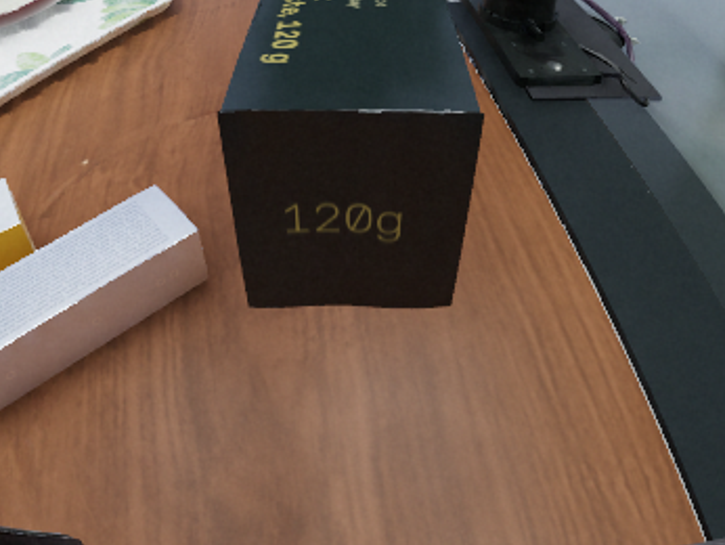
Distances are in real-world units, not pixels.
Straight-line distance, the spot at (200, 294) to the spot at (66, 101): 22.3 cm.
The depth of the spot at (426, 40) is 9.9 cm.
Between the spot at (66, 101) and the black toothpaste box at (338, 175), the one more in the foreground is the black toothpaste box at (338, 175).
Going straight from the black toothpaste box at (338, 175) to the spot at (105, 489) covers 20.2 cm.
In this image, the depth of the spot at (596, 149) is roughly 38.1 cm.
